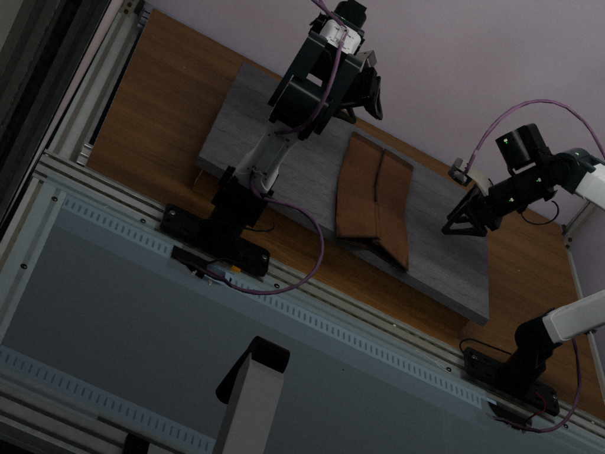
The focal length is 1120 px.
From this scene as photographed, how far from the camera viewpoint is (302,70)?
1635mm

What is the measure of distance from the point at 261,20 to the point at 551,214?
866 millimetres

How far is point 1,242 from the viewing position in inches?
65.18

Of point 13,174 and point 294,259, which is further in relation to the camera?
point 294,259

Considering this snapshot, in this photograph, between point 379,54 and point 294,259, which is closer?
point 294,259

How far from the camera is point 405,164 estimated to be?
91.88 inches

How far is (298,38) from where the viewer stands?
2559 mm

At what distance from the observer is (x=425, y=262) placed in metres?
2.083

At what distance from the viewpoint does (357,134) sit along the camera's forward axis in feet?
7.622

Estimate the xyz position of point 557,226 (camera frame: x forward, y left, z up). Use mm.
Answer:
(2735, -622, 2)

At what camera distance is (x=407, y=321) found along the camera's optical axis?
2.059m

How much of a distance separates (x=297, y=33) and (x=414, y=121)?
352 millimetres

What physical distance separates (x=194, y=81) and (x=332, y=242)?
1.737ft

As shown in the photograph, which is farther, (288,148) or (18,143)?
(288,148)

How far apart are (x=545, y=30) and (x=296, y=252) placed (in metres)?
0.874

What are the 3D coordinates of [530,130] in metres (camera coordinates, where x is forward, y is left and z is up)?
(1.924, -0.391, 0.165)

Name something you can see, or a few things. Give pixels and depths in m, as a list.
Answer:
- brown shirt (369, 166): 2.241 m

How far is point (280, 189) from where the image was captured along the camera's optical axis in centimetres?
201.2
